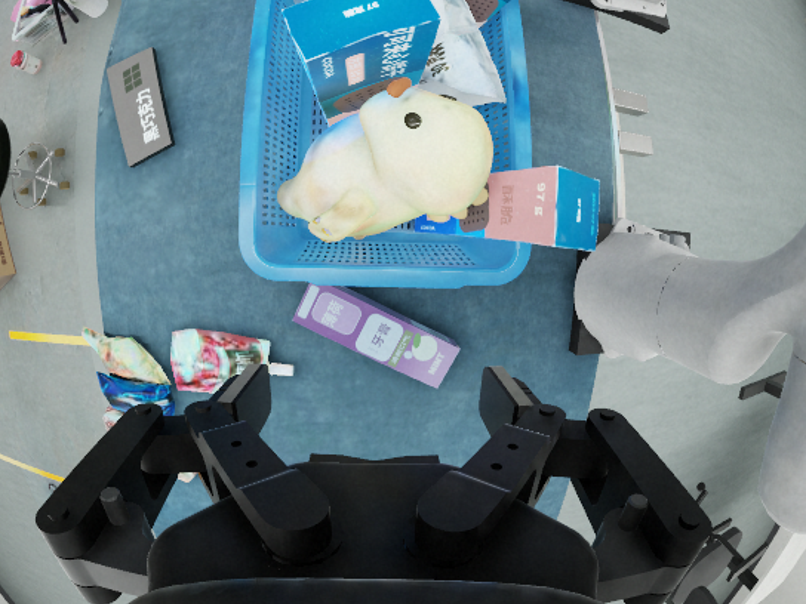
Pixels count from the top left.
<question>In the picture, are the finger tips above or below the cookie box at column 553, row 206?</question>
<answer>below</answer>
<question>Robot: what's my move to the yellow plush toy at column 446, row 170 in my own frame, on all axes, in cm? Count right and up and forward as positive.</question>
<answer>4.8, 10.1, 11.3</answer>
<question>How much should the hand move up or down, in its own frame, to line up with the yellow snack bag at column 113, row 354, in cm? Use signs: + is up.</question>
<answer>-9.3</answer>
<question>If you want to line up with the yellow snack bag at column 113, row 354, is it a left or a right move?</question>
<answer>left</answer>
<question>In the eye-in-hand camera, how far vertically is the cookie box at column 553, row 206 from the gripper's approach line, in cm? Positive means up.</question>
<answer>7.8</answer>
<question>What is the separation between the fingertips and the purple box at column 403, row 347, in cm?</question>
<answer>26.6</answer>
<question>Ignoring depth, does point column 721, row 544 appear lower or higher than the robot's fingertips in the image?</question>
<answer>lower</answer>
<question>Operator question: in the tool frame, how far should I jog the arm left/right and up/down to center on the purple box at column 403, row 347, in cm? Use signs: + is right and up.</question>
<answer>3.0, -7.2</answer>
